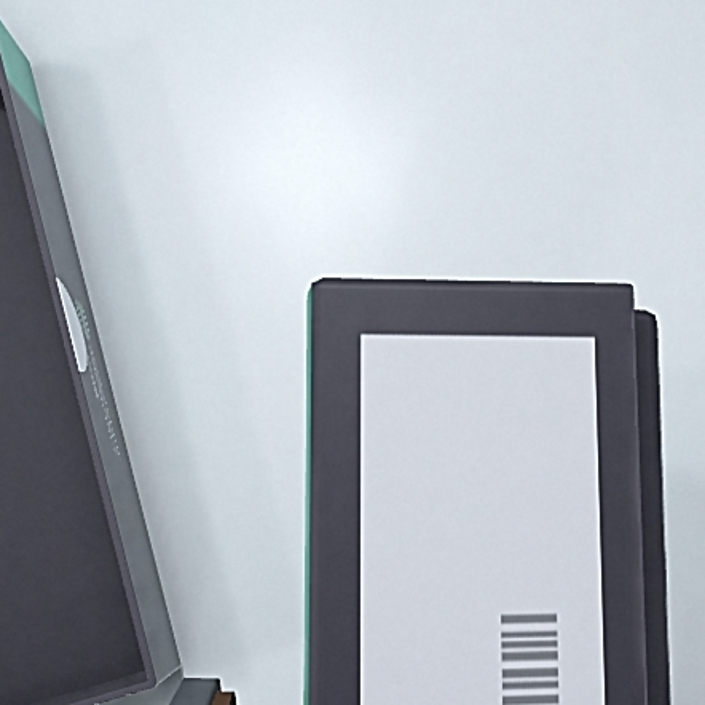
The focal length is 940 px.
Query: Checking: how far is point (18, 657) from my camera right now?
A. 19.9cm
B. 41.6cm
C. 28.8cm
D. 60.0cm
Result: C.
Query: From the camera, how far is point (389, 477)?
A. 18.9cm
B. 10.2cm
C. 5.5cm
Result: B.
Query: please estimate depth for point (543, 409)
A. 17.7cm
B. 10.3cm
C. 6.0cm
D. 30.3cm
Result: B.
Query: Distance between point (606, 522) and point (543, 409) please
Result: 1.4cm
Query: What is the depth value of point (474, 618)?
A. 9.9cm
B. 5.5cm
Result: A.
